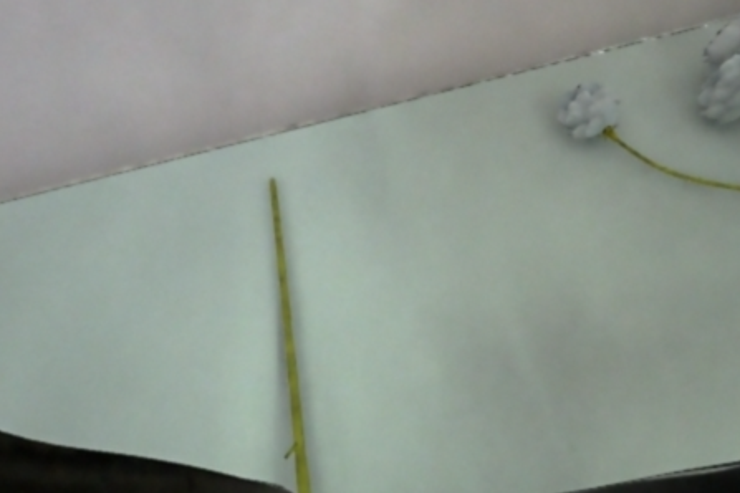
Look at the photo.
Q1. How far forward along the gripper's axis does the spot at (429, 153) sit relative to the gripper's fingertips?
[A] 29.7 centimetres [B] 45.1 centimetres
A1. A

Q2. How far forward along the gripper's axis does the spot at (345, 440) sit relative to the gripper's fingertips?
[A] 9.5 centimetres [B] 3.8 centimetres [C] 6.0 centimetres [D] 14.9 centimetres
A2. D

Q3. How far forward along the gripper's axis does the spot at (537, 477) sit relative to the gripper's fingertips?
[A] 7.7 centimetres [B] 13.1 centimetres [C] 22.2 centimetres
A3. B

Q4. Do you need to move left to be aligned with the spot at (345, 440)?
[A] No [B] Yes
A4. B

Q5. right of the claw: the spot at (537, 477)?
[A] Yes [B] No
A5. A

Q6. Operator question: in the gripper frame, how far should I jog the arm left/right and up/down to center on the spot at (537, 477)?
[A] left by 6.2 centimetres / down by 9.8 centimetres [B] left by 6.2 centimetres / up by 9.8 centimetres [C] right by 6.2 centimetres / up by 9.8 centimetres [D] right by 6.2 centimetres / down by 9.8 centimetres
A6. D

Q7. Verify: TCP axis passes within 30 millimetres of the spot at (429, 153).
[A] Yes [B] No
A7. B

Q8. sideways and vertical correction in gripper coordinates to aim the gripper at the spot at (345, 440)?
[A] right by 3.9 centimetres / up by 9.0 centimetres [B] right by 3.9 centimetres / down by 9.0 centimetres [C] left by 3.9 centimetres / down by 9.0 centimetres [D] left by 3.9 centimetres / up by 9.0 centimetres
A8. C

